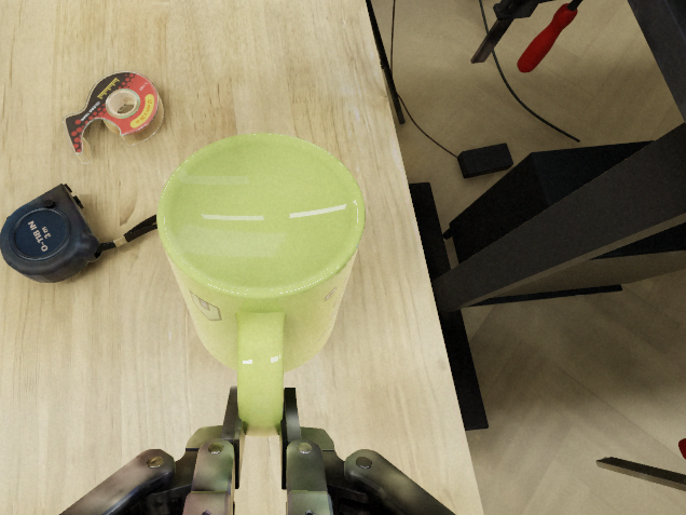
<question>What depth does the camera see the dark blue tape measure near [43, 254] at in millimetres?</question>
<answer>It's roughly 251 mm from the lens.</answer>
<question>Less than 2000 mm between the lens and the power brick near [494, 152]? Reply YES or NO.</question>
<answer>YES</answer>
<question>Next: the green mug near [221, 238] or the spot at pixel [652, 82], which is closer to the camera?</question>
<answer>I'd say the green mug near [221, 238].</answer>
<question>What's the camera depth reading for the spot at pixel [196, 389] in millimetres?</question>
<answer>It's about 280 mm away.</answer>
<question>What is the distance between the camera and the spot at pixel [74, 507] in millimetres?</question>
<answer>101 mm, roughly.</answer>
